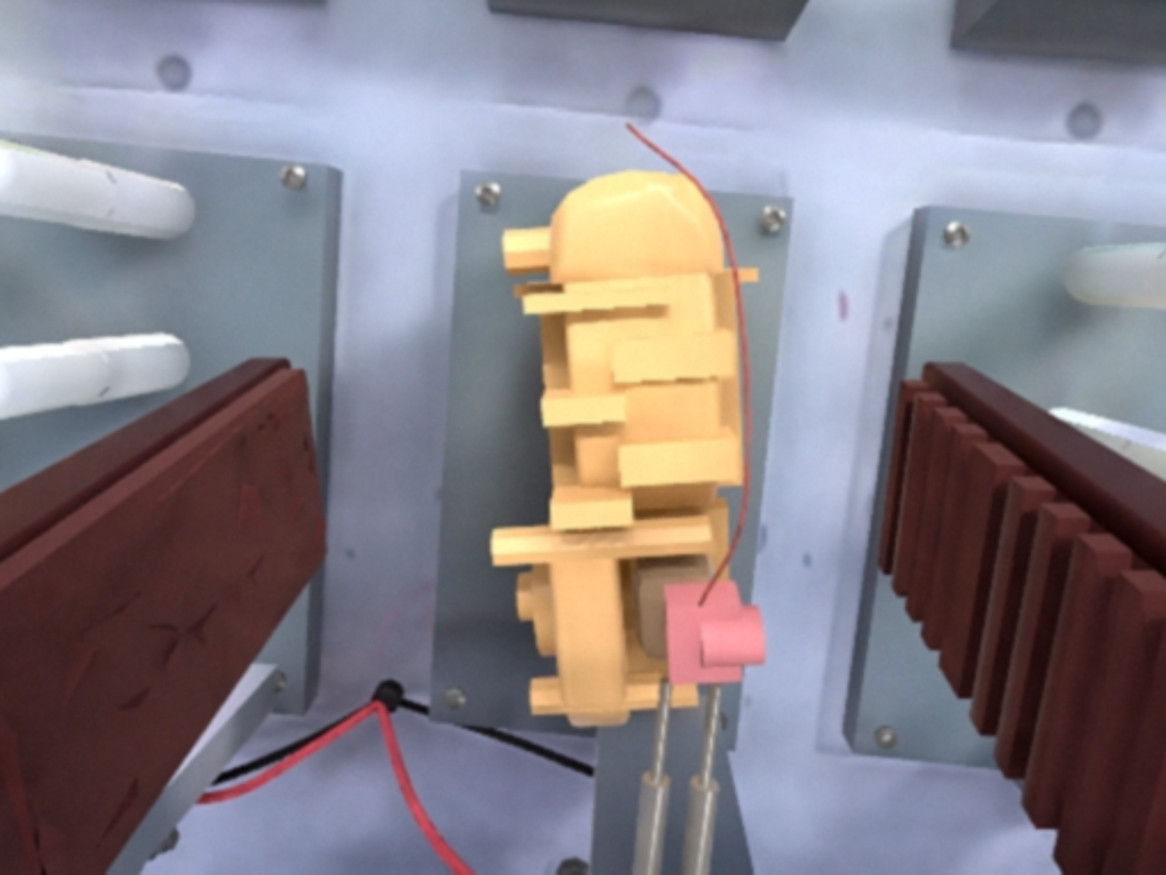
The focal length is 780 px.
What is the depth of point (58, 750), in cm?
4.3
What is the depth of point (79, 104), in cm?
16.8
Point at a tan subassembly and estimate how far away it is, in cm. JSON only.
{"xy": [608, 537], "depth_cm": 9.4}
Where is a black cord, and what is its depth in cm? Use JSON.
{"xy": [395, 692], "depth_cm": 17.7}
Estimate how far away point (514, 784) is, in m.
0.184
